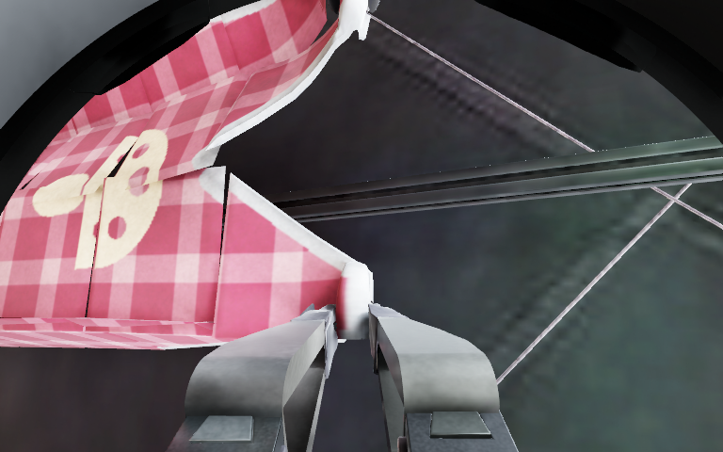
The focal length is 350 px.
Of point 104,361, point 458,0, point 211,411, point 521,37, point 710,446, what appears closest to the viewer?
point 211,411

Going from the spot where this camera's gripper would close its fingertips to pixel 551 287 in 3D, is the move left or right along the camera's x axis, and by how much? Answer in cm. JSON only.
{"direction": "right", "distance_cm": 12.1}

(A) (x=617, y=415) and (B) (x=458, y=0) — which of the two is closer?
(A) (x=617, y=415)

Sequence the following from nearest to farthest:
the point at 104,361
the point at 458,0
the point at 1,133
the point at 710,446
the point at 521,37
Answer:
the point at 1,133, the point at 710,446, the point at 521,37, the point at 458,0, the point at 104,361

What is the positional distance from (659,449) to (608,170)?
15.0 centimetres

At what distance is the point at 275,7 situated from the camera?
8.01 inches

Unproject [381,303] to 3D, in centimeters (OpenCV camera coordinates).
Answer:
(1.4, 5.5, 24.8)

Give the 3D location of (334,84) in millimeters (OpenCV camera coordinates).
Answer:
(-24, -124, 306)

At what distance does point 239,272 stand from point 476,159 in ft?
0.582

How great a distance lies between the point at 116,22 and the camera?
1.3cm

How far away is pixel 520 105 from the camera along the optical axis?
0.241m

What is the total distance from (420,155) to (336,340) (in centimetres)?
16.7

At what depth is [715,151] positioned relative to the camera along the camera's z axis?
0.619 feet

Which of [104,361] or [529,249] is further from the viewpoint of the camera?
[104,361]

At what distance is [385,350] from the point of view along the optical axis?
0.328 ft

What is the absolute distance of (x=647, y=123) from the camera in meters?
0.220

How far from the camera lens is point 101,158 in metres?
0.222

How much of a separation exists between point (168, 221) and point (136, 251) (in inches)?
0.98

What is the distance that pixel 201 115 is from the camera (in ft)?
0.678

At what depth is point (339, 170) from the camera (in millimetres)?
284

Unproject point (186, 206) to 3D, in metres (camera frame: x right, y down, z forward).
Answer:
(-0.091, -0.010, 0.183)

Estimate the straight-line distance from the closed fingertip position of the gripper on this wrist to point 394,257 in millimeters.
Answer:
106

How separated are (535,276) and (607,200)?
2.55 inches

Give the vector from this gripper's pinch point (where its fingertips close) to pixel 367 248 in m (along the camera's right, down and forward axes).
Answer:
(0.008, -0.019, 0.110)

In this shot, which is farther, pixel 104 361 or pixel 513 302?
pixel 104 361

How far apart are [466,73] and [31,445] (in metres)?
0.500

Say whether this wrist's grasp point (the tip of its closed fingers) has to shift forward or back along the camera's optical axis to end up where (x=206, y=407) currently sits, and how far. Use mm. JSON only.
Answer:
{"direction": "back", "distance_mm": 79}
